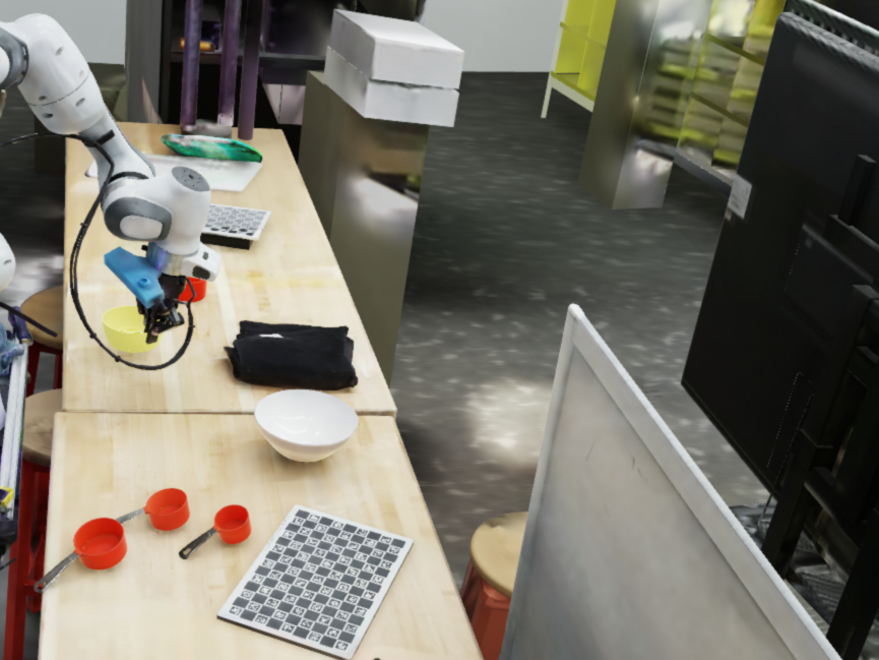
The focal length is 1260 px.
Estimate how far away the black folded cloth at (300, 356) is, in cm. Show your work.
True span ~ 23.9 cm
Edges: (226, 352), (352, 359)
Span in pixels = sqrt((352 - 226)**2 + (359 - 352)**2) = 126 px
Distance = focal length * true span / span in pixels = 1260 * 23.9 / 126 = 239.0 cm
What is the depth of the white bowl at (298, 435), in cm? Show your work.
True span ~ 17.1 cm
Edges: (257, 426), (357, 426)
Span in pixels = 357 - 257 = 100 px
Distance = focal length * true span / span in pixels = 1260 * 17.1 / 100 = 215.5 cm
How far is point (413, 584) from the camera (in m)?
1.881
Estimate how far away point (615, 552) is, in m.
1.690
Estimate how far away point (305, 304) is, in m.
2.650
